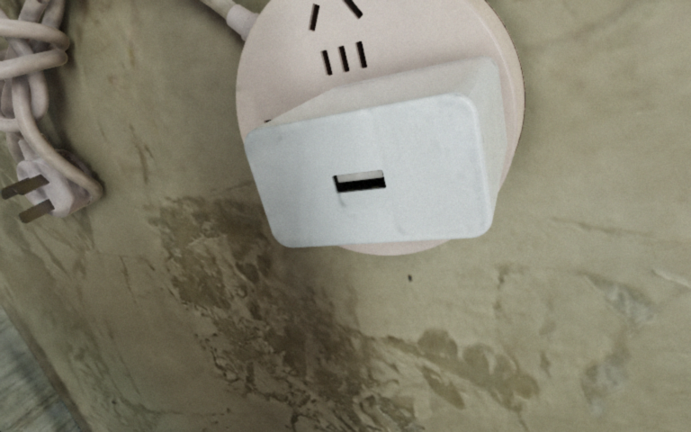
> Who is nearer to the camera, the bundled pink power cord @ (x=53, y=189) or the white plug @ (x=397, y=187)?
The white plug
> Is the surface at (x=264, y=163) less than 30 cm out from the lens? Answer yes or no.
Yes
> Checking: how far is the bundled pink power cord @ (x=53, y=189) from the white plug @ (x=397, y=187)? Report lengths in cm.
Around 22.7 cm
> Is the separation between the surface at (x=506, y=406) and the camera under 40 cm? Answer yes or no.
Yes
> Measure the straight-line distance from the surface at (x=67, y=176) to the surface at (x=264, y=163). Report lengths in cm.
Around 17.9 cm
> Tell which is farther away: the surface at (x=52, y=409) or the surface at (x=516, y=365).
The surface at (x=52, y=409)
